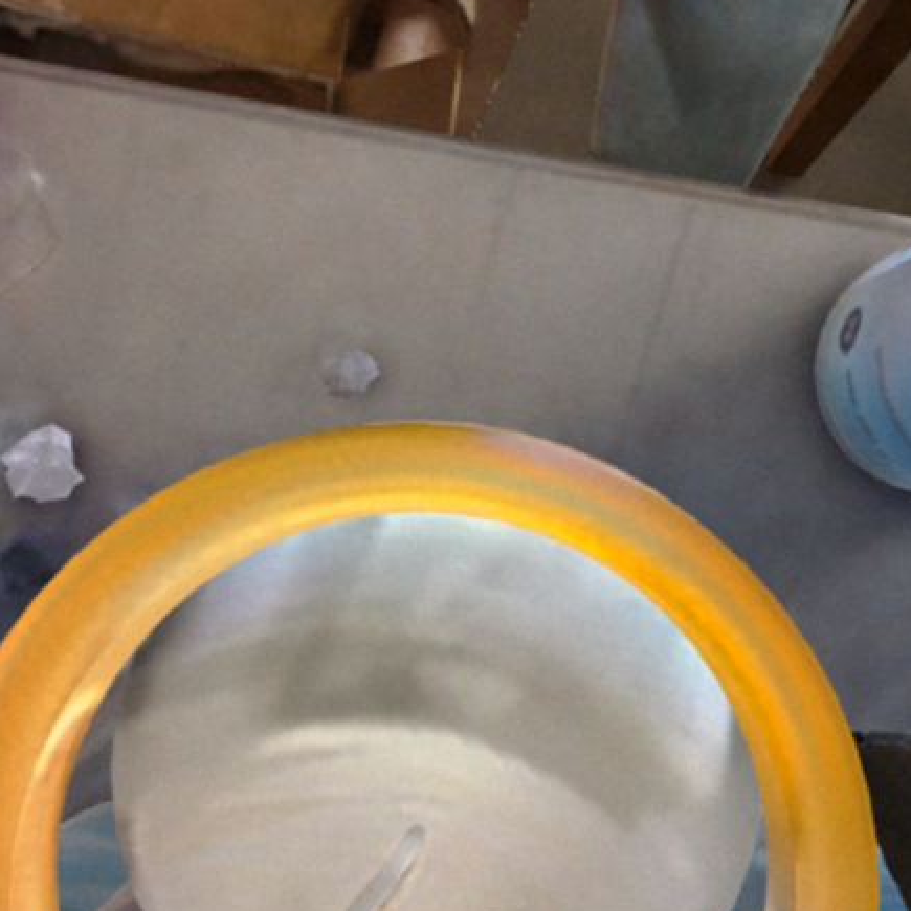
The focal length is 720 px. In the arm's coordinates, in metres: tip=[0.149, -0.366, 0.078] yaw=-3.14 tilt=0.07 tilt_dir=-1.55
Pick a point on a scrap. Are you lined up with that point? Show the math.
Scrap: at (32, 476)
Going straight down, the gripper lands at: (453, 735)
Error right in the image ≈ -0.123 m
Error up in the image ≈ 0.031 m
Image right, in the arm's axes = (cos(yaw), sin(yaw)) = (cos(-3.14), sin(-3.14)) = (-1.000, -0.002)
Image up, in the arm's axes = (-sin(yaw), cos(yaw)) = (0.002, -1.000)
Move = error right × image right + error up × image up = -0.123 × (-1.000, -0.002) + 0.031 × (0.002, -1.000) = (0.123, -0.031) m
Target = tip + move = (0.149, -0.366) + (0.123, -0.031) = (0.272, -0.397) m
Distance to move = √(0.123² + (-0.031)²) = 0.127 m
Lined up (within 0.02 m)? 0.127 ≥ 0.02, so no
